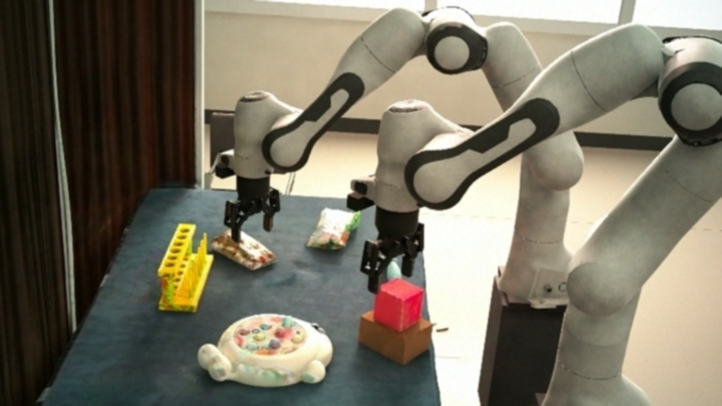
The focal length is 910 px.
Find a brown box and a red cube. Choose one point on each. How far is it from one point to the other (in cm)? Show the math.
Brown box: at (412, 346), depth ~ 178.0 cm
Red cube: at (400, 297), depth ~ 175.3 cm
Offset across the image ~ 10.1 cm
Depth offset = 178.0 - 175.3 = 2.7 cm
Distance = sqrt(offset across the image**2 + depth offset**2) = sqrt(10.1**2 + 2.7**2) = 10.5 cm
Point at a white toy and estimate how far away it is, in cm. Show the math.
Pixel: (301, 347)
Opposite edges: (206, 344), (331, 356)
Size in pixels = sqrt((331 - 206)**2 + (356 - 344)**2) = 126 px
True size ~ 24.0 cm
Distance = focal length * true size / size in pixels = 910 * 24.0 / 126 = 173.3 cm
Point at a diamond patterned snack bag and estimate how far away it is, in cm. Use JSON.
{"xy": [239, 253], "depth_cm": 208.3}
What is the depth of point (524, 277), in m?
2.00
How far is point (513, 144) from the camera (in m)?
1.35
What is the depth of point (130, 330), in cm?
182.5
